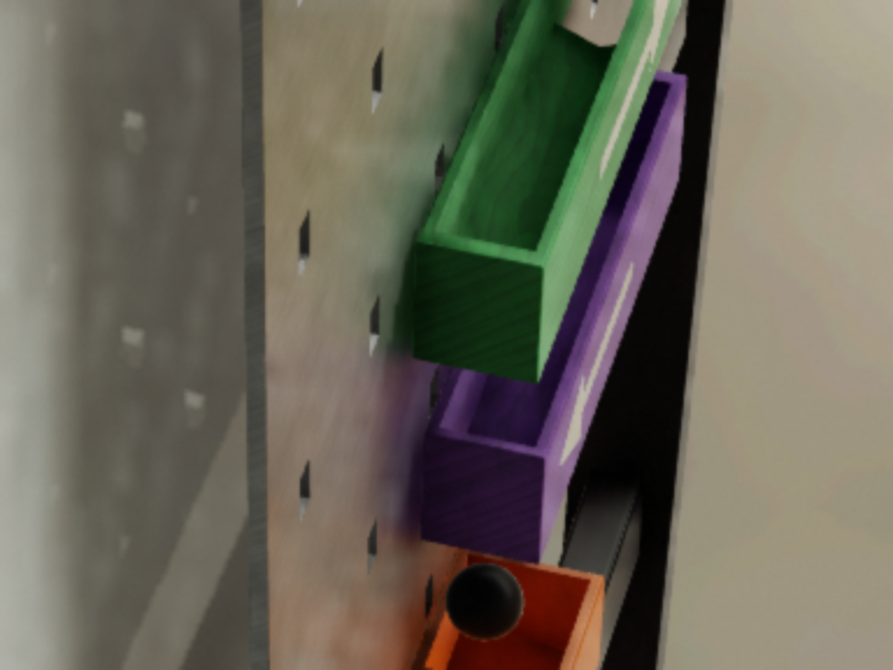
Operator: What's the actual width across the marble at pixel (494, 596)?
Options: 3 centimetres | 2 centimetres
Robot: 2 centimetres
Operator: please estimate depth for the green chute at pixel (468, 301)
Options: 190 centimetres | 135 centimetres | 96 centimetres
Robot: 96 centimetres
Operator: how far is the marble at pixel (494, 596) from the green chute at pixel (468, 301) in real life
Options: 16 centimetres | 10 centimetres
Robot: 10 centimetres
